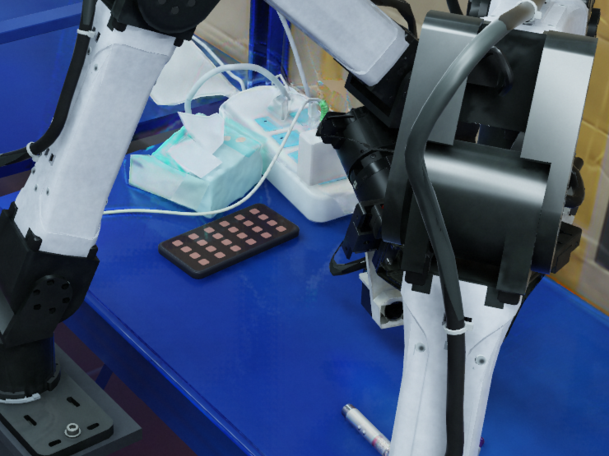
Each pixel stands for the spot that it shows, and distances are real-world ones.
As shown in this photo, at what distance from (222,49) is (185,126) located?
32.0 cm

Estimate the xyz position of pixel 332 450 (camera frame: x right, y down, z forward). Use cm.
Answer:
(2.3, 18.4, 110.8)

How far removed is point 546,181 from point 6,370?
56.3 cm

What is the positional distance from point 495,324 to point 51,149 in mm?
452

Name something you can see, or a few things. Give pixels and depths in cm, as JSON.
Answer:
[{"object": "thick white power cord", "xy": [285, 94], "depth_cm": 155.1}, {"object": "black rectangular slab", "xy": [202, 251], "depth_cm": 133.1}, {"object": "white keychain flashlight", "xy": [368, 430], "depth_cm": 111.5}]

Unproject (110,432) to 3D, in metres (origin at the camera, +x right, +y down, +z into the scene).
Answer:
(-0.157, 0.166, 1.088)

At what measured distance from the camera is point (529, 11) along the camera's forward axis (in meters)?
0.715

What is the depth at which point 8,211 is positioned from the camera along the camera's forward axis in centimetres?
107.5

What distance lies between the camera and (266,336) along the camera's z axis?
123.5cm

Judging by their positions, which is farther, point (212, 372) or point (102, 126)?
point (212, 372)

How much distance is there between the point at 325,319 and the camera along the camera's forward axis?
1.262 metres

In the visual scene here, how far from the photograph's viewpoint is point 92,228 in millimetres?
1054

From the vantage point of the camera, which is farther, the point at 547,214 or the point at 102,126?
the point at 102,126

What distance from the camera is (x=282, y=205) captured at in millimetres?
1429

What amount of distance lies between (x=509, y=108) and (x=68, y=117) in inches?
16.00

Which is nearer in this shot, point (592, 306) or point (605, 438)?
point (605, 438)

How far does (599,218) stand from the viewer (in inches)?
50.11

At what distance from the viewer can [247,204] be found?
1426 millimetres
